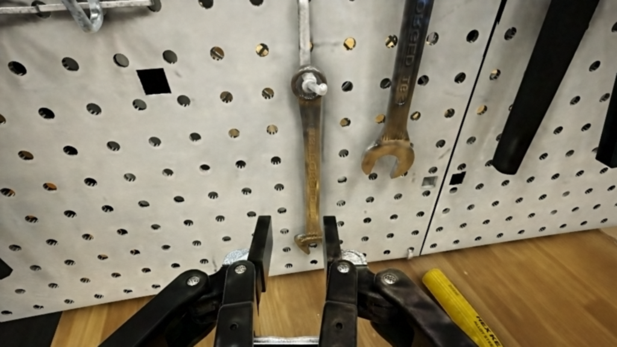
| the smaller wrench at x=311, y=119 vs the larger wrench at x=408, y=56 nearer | larger wrench |
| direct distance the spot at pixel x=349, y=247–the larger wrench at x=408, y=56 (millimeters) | 188 |
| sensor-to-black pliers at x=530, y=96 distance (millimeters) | 164 |
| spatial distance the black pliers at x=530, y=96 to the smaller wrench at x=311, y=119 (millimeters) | 128 |
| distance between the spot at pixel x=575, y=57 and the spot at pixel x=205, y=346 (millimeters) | 354 |
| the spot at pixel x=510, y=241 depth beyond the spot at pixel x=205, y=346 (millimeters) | 75 |
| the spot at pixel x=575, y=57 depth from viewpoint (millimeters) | 190 |
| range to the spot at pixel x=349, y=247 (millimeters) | 278 |
